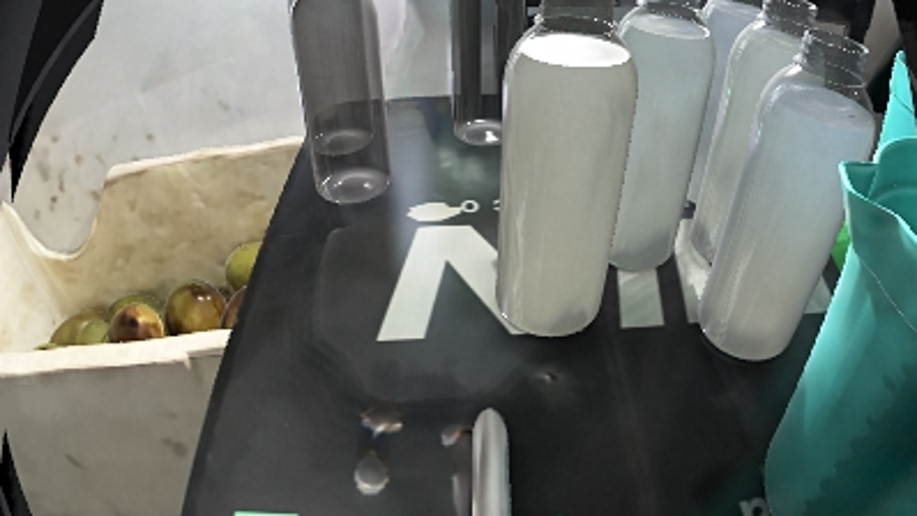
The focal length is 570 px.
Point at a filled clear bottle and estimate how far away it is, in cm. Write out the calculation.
Position in the image: (549, 173)
Endpoints: (500, 157), (626, 162)
Size in pixels = √((626 − 500)² + (162 − 157)²) = 126 px
Physical size ≈ 6.5 cm
Distance from the camera = focal length × physical size ÷ size in pixels = 570 × 6.5 ÷ 126 = 29.4 cm
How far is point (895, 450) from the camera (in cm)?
16.3
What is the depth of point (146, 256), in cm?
102.6
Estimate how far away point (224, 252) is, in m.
1.054
